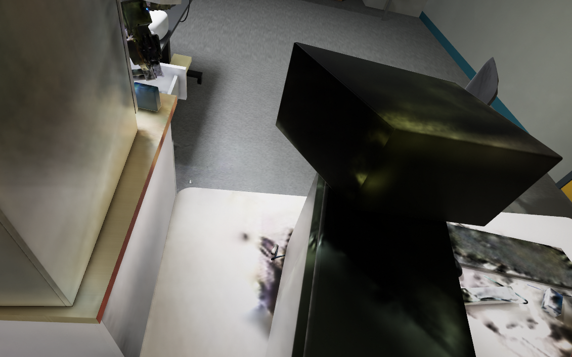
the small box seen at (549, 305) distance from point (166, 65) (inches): 55.4
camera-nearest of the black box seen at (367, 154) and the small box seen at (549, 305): black box
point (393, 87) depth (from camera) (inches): 18.4
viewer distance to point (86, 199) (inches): 21.7
